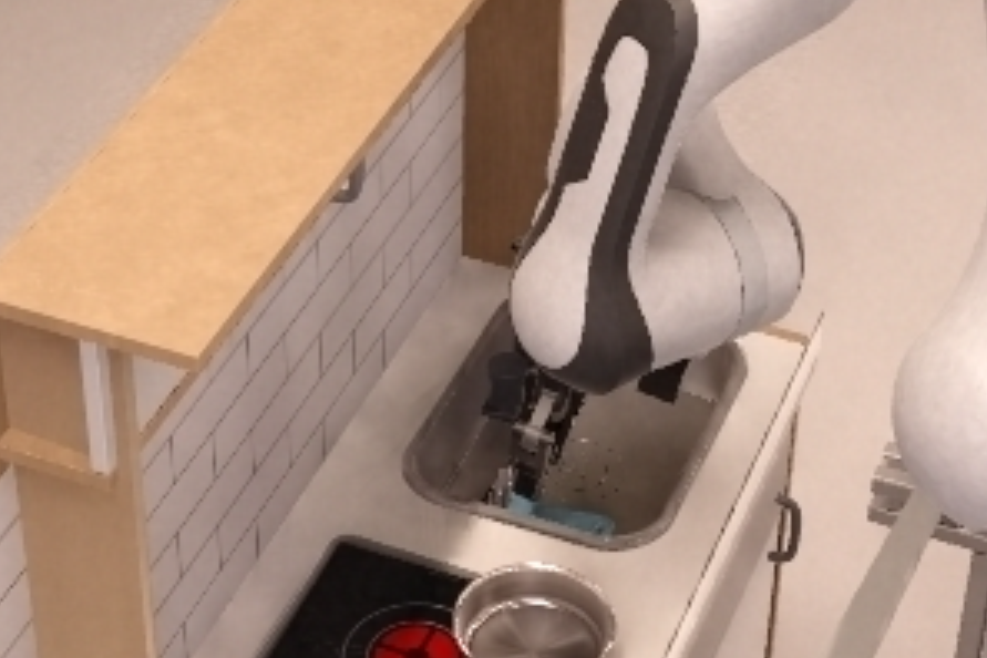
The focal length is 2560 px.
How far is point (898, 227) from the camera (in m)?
2.824
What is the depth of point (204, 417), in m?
1.515
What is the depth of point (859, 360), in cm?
263.8
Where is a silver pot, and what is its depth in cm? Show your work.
Position in the image: (553, 633)
Edge pixels: (455, 638), (613, 638)
Apparent size = 613 - 455 = 158 px
Real size ≈ 9.8 cm
Depth = focal length * real size / apparent size = 2560 * 9.8 / 158 = 158.8 cm
